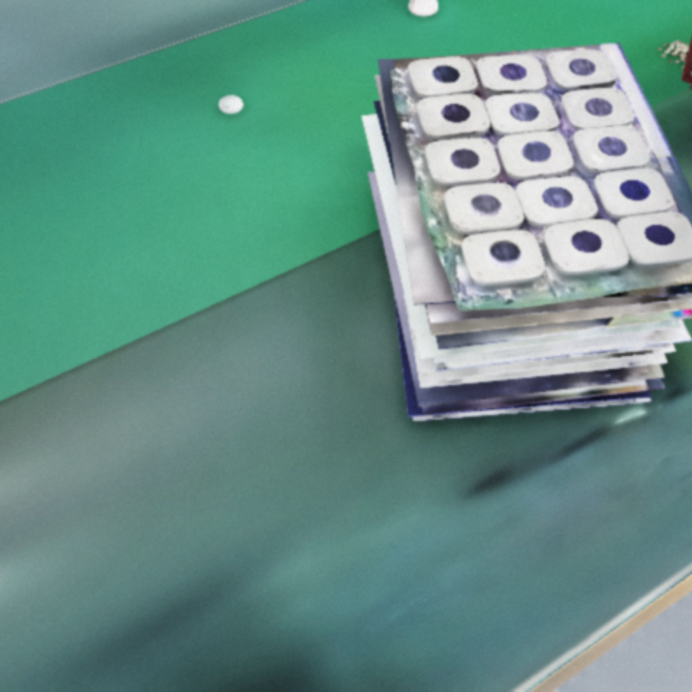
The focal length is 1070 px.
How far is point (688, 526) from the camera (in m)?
0.684
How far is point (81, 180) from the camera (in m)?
0.842
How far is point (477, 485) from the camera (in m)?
0.692
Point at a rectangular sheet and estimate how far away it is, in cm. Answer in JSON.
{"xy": [545, 196], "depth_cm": 64.5}
